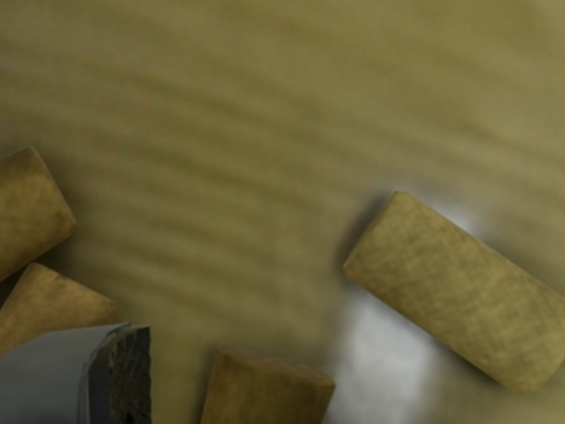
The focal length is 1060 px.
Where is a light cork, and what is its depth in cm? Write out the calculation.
Pixel: (493, 306)
Edge pixels: (367, 227), (562, 361)
Size in the image = sqrt((562 - 367)^2 + (361 - 227)^2) = 237 px
Physical size ≈ 4.1 cm
Distance from the camera = focal length * physical size / size in the image = 1060 * 4.1 / 237 = 18.3 cm
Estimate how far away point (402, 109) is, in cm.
20.7
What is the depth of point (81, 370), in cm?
12.8
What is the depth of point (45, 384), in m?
0.13
